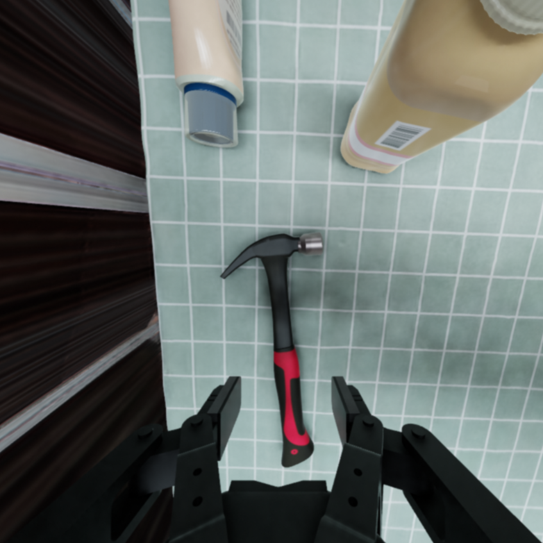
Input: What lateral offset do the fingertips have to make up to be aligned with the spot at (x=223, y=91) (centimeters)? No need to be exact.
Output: Left by 5cm.
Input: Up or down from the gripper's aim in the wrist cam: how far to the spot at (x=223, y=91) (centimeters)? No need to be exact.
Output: Up by 22cm.
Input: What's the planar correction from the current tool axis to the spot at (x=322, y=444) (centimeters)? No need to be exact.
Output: Right by 4cm and down by 16cm.
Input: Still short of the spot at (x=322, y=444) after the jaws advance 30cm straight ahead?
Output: No.
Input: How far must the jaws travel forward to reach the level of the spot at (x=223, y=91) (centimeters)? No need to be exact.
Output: About 3cm.
